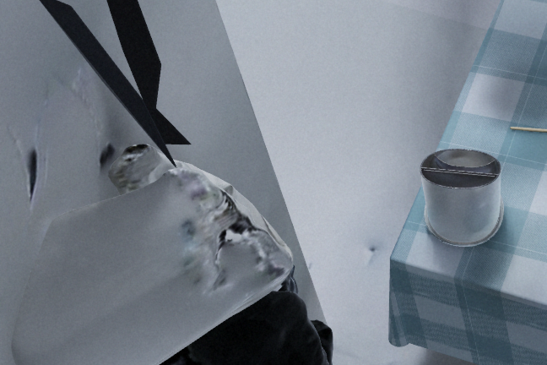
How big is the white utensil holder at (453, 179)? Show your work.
Physical size ≈ 14.8 cm
Edges: (459, 148), (465, 246)
Apparent size = √((465 - 459)² + (246 - 148)²) = 98 px
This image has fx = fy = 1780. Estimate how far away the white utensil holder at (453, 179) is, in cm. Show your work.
Distance from the camera = focal length · physical size / apparent size = 1780 · 14.8 / 98 = 268.8 cm
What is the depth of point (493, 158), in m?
2.613
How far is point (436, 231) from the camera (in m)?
2.668
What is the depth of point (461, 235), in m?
2.641
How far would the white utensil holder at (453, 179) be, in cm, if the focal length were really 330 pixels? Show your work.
Distance from the camera = focal length · physical size / apparent size = 330 · 14.8 / 98 = 49.8 cm
